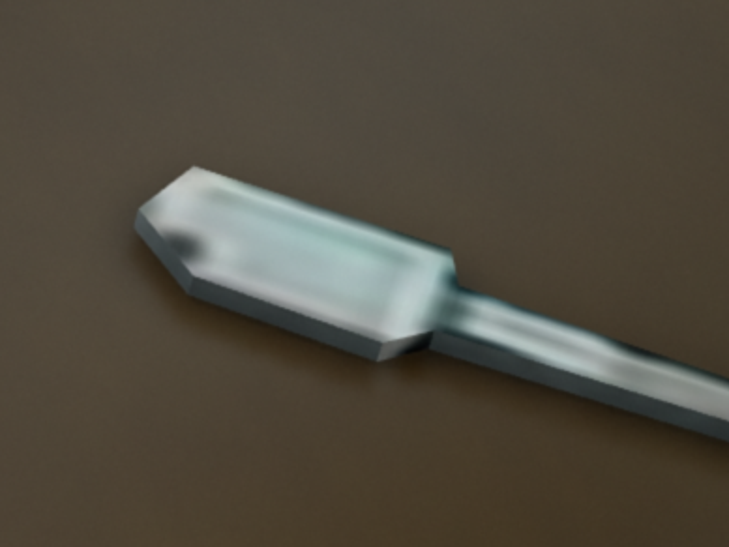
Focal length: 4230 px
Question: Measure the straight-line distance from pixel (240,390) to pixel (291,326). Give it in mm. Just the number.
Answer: 14

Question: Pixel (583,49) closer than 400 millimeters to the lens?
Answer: no

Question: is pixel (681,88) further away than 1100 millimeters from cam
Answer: no

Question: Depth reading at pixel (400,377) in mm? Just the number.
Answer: 514

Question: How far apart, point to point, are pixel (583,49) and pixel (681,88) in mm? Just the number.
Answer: 15

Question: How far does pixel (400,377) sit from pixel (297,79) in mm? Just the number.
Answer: 65

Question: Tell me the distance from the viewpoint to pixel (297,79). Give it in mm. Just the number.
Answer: 564

